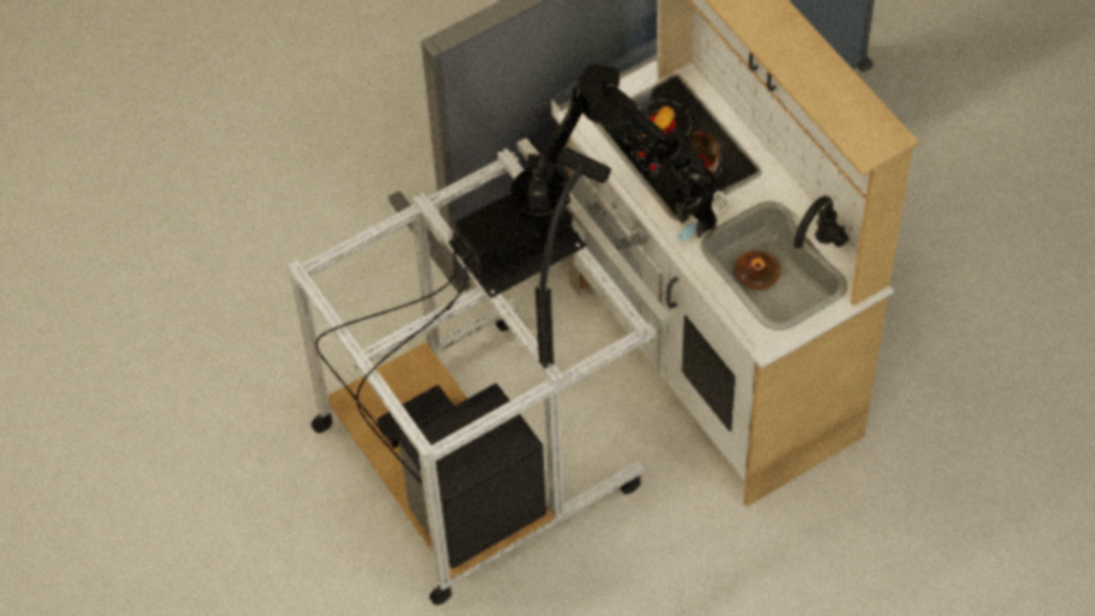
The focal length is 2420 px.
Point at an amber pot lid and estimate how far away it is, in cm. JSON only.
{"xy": [757, 274], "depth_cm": 433.4}
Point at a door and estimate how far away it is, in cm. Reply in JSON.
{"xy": [693, 365], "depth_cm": 446.9}
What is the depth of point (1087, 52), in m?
5.20
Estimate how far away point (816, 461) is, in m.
4.65
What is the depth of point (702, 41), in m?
4.44
